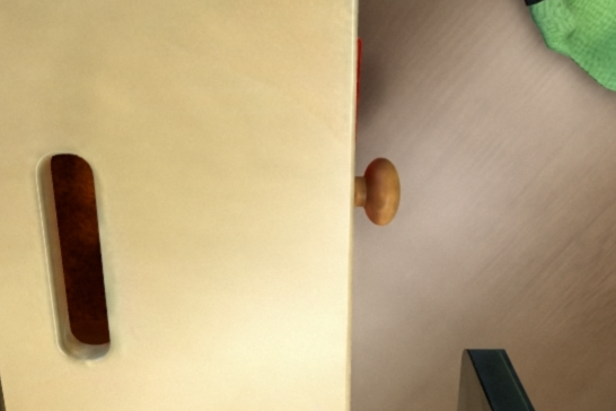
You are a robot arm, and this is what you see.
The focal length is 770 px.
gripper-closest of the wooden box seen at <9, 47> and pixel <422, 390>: The wooden box
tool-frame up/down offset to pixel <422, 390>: 110 mm down
